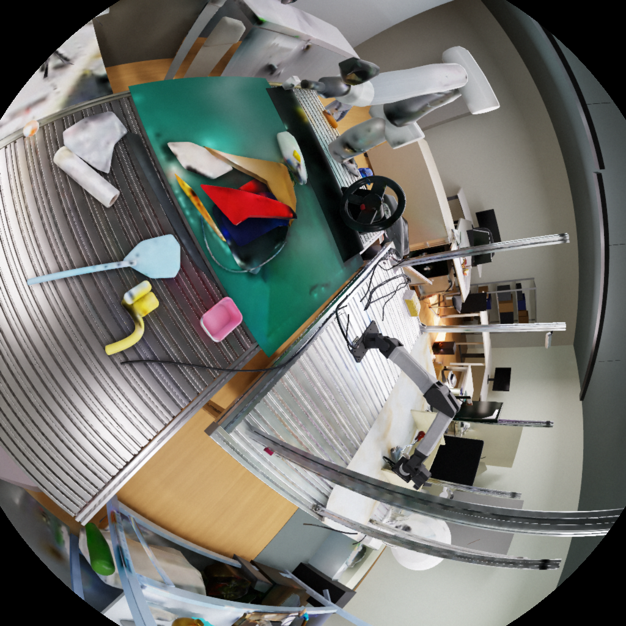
Is the light blue utensil seen at (164, 254) at a shallower depth than the pink basket seen at (228, 320)? Reply YES or NO. Answer: YES
Estimate the distance from the camera to the spot at (381, 346). Answer: approx. 91.0cm
how far is it the spot at (186, 460) to the pink basket seen at (228, 320) Answer: approx. 102.4cm
Along the viewing direction, how far away is the spot at (418, 411)? Answer: approx. 127.4cm
The spot at (247, 312) or the spot at (195, 332), farther from camera? Answer: the spot at (247, 312)
